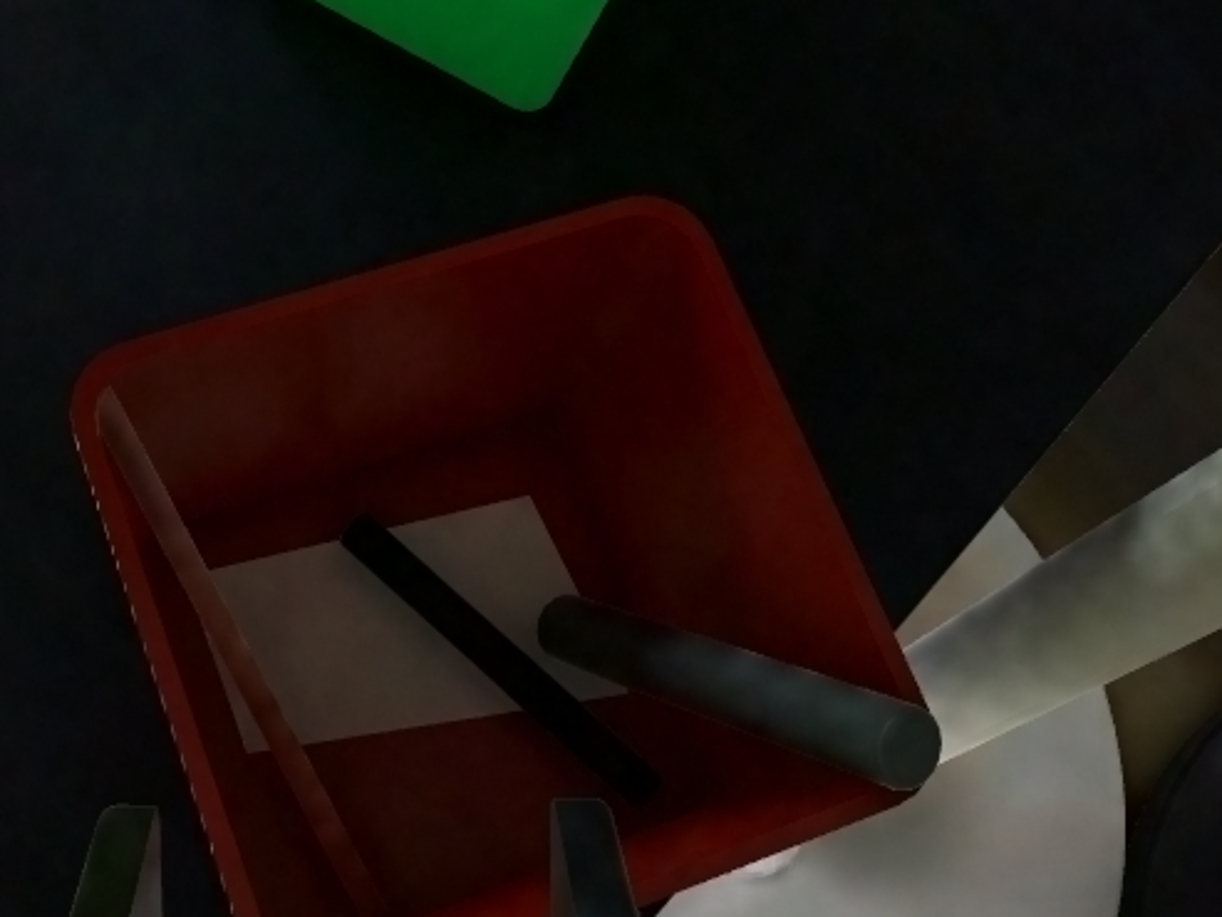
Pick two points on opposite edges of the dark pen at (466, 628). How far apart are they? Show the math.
Physical size ≈ 9.2 cm
Endpoints: (349, 523), (654, 797)
Size in the image = sqrt((654 - 349)^2 + (797 - 523)^2) = 410 px
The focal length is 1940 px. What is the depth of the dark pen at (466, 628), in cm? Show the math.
Distance from the camera = focal length * physical size / size in the image = 1940 * 9.2 / 410 = 43.5 cm
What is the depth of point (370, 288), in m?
0.384
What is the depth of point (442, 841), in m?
0.435
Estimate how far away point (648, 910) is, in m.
0.439
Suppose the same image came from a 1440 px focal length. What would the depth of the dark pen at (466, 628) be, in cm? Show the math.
Distance from the camera = focal length * physical size / size in the image = 1440 * 9.2 / 410 = 32.3 cm
